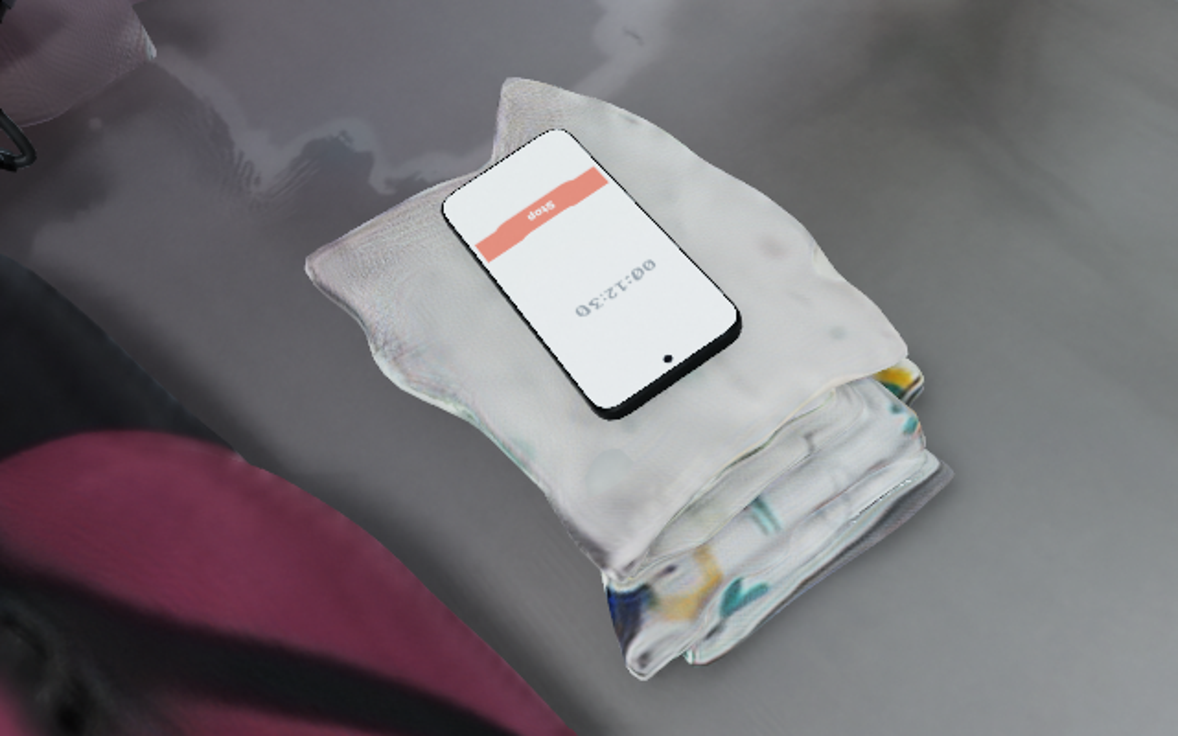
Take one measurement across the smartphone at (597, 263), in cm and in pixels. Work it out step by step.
True span ≈ 7.0 cm
Edges: (523, 321), (653, 220)
Apparent span = √((653 - 523)² + (321 - 220)²) = 165 px
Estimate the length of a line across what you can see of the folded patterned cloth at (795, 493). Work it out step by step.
True span ≈ 14.3 cm
Edges: (614, 632), (909, 407)
Apparent span = √((909 - 614)² + (632 - 407)²) = 371 px
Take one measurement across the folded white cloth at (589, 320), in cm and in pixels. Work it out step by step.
True span ≈ 15.6 cm
Edges: (473, 424), (745, 183)
Apparent span = √((745 - 473)² + (424 - 183)²) = 363 px
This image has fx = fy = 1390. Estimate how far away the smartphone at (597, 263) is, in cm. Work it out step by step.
Distance from the camera = focal length × true span / apparent span = 1390 × 7.0 / 165 = 59.0 cm
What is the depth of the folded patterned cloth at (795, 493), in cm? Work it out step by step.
Distance from the camera = focal length × true span / apparent span = 1390 × 14.3 / 371 = 53.6 cm
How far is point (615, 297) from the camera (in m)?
0.57
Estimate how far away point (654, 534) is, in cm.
51.3
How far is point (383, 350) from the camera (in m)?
0.63
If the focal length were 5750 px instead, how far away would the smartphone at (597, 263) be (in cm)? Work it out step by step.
Distance from the camera = focal length × true span / apparent span = 5750 × 7.0 / 165 = 243.9 cm
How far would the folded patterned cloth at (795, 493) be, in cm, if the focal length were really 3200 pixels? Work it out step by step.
Distance from the camera = focal length × true span / apparent span = 3200 × 14.3 / 371 = 123.3 cm
